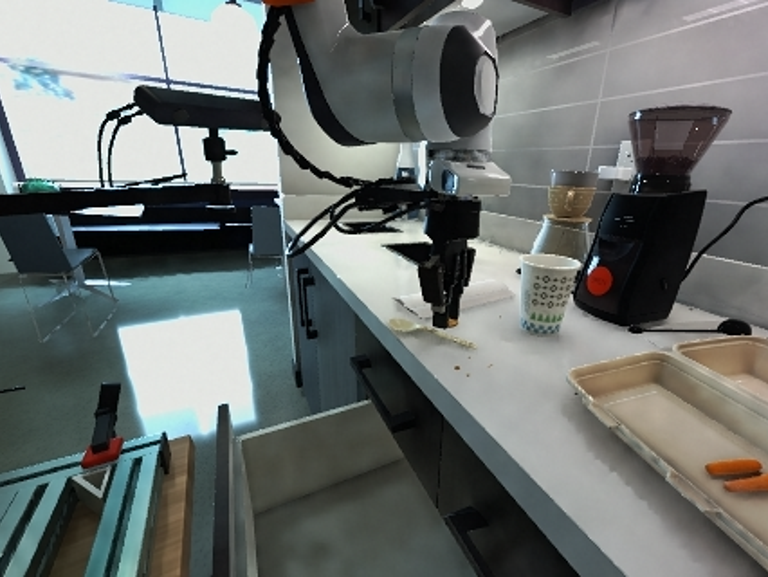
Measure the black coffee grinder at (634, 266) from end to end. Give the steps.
Physical size: about 24.7 cm
Endpoints: (614, 324), (667, 175)
Apparent size = sqrt((667 - 614)^2 + (324 - 175)^2) = 158 px
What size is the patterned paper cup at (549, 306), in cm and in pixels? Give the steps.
Physical size: about 13.4 cm
Endpoints: (549, 254), (549, 337)
Apparent size = 337 - 254 = 83 px
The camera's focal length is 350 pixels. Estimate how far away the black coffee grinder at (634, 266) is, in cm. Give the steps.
Distance from the camera = focal length * physical size / apparent size = 350 * 24.7 / 158 = 54.7 cm
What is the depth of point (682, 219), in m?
0.541
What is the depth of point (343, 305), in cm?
82.5
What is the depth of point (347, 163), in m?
1.577
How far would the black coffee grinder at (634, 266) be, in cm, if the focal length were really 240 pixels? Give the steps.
Distance from the camera = focal length * physical size / apparent size = 240 * 24.7 / 158 = 37.5 cm
